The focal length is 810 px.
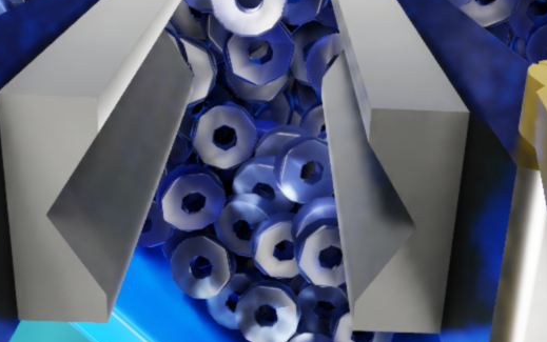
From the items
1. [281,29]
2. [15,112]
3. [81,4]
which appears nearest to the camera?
[15,112]

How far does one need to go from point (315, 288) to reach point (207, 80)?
56 mm

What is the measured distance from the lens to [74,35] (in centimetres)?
7.9

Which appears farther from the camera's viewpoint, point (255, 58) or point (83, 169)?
point (255, 58)

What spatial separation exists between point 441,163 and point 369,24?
1.17 inches

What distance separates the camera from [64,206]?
0.225 feet

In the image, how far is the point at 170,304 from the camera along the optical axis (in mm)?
186

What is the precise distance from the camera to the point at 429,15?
90mm

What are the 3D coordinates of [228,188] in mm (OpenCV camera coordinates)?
(-11, 4, 190)

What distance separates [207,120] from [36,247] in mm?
110

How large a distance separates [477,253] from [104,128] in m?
0.043

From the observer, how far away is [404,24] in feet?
0.292

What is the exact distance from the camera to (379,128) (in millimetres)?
62

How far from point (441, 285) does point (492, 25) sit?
11.5 cm

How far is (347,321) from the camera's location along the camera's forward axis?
184 millimetres

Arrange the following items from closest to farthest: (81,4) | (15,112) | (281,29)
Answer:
(15,112) < (81,4) < (281,29)

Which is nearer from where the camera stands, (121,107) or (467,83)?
(467,83)

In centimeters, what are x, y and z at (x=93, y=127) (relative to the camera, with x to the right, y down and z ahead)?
(-1.4, -0.3, 6.2)

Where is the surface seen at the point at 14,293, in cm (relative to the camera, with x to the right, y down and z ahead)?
(-2.1, 1.0, 6.7)

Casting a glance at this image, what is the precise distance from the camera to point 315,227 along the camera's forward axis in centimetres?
16.7

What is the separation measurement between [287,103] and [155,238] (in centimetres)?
4.2

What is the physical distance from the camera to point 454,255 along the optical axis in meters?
0.065

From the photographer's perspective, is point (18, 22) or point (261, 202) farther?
point (261, 202)
